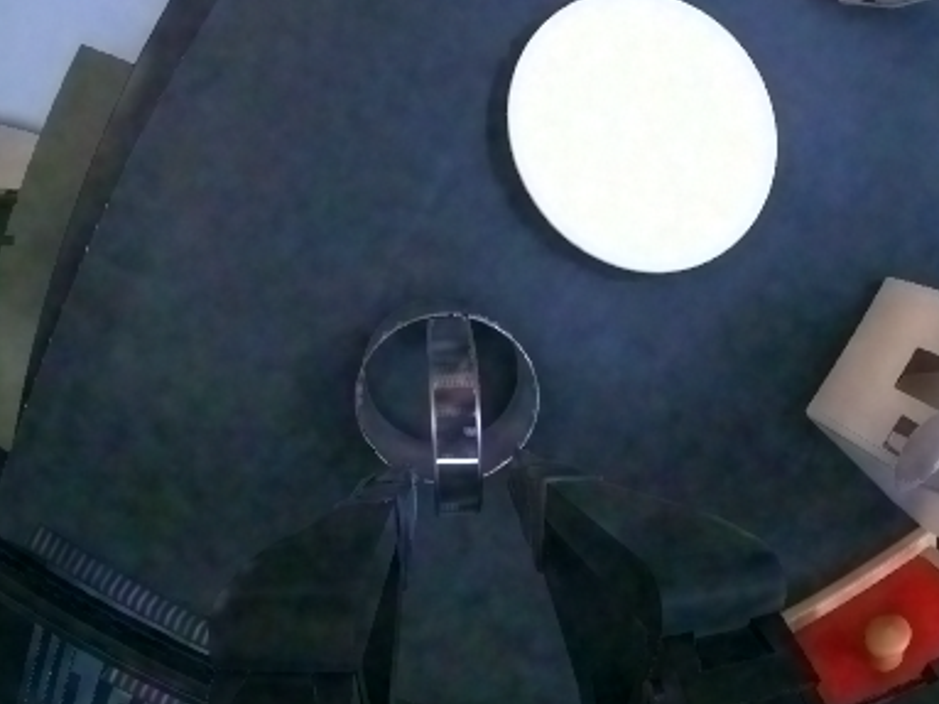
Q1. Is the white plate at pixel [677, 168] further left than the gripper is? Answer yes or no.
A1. no

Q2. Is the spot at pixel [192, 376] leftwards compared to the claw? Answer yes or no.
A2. yes

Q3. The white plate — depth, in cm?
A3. about 18.1 cm

